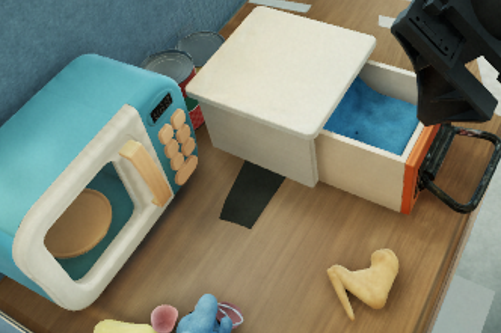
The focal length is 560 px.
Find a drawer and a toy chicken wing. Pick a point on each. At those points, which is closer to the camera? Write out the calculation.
Drawer: pixel (364, 174), depth ~ 54.9 cm
Toy chicken wing: pixel (368, 290), depth ~ 49.8 cm
Compare the depths: 49.8 < 54.9
Closer: toy chicken wing
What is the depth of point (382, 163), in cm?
52.1
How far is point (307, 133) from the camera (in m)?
0.518
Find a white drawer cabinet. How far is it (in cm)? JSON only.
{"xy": [282, 112], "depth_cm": 53.8}
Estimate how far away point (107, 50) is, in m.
0.611
